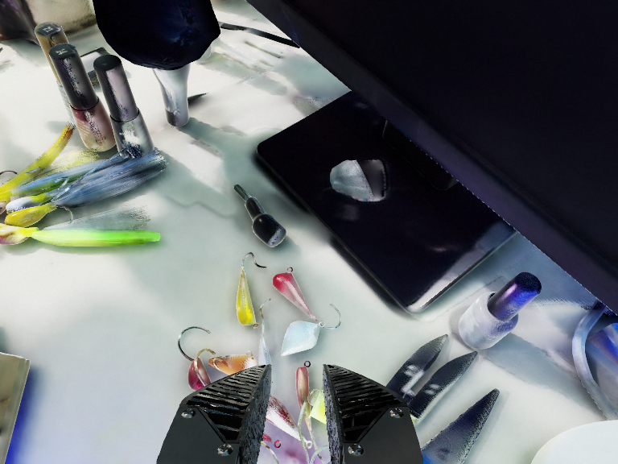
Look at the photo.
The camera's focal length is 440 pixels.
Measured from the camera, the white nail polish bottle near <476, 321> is 28.6 cm away.
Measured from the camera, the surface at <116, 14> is 28.6 cm away.
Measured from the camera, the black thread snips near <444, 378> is 29.1 cm away.
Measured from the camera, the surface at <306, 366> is 28.9 cm away.
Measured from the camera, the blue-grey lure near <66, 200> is 33.9 cm away.
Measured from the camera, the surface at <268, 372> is 19.5 cm away.
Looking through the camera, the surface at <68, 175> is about 35.0 cm away.
